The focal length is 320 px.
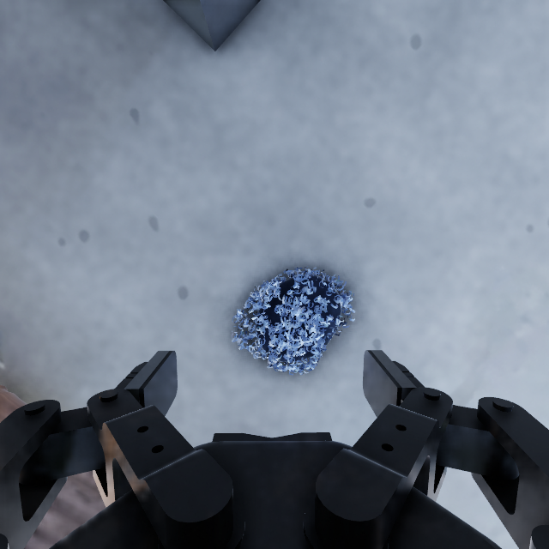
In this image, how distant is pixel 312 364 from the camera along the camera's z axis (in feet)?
0.65

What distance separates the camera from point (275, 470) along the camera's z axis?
0.231 feet

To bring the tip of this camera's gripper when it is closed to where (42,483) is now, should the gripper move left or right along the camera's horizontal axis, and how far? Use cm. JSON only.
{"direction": "left", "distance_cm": 6.4}

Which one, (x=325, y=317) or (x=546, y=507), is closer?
(x=546, y=507)

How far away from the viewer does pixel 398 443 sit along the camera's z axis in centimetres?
7.0

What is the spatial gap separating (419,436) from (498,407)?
0.04 metres

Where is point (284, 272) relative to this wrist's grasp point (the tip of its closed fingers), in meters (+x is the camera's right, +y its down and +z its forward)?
(0.008, -0.044, 0.056)

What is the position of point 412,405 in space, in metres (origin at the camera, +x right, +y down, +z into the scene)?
(0.041, 0.039, 0.095)

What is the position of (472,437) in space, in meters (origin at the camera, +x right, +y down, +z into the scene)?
(0.058, 0.047, 0.092)

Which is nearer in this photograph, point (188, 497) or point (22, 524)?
point (188, 497)

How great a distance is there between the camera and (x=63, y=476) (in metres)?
0.09

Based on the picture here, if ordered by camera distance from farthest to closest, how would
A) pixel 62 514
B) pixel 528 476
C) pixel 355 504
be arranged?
pixel 62 514 → pixel 528 476 → pixel 355 504

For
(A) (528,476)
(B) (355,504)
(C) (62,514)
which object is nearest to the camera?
(B) (355,504)

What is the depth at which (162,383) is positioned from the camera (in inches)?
4.91

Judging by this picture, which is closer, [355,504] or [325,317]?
[355,504]

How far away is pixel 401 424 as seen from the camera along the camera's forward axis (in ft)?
0.25

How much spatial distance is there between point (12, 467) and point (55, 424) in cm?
1.8

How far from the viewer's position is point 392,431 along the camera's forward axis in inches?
2.95

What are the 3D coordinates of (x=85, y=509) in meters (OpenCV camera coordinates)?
(-0.103, 0.128, 0.172)

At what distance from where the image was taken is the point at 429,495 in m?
0.08

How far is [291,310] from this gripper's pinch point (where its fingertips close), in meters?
0.04

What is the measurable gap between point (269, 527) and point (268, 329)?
140 mm

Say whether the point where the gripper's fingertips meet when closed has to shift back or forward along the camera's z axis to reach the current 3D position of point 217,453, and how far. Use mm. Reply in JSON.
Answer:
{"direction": "back", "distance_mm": 75}

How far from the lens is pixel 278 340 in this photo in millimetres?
196

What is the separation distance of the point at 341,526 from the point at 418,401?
5.7cm

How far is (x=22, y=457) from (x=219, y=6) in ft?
0.72

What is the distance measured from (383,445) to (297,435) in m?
0.02
